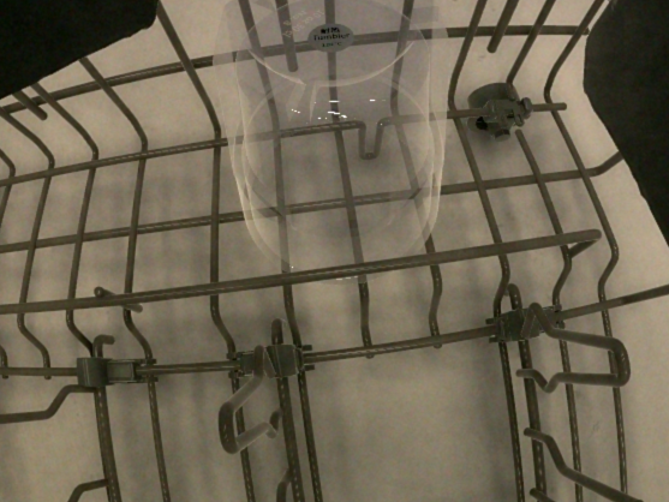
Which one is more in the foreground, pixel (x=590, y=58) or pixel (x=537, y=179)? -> pixel (x=590, y=58)
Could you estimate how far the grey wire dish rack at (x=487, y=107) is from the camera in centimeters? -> 21.0 centimeters
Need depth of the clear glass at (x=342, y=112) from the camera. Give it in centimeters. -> 10.2 centimeters
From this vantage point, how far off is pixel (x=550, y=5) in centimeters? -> 14.7 centimeters
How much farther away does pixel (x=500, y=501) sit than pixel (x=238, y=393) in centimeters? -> 9.0 centimeters
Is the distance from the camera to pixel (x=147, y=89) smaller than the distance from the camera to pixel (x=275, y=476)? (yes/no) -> no
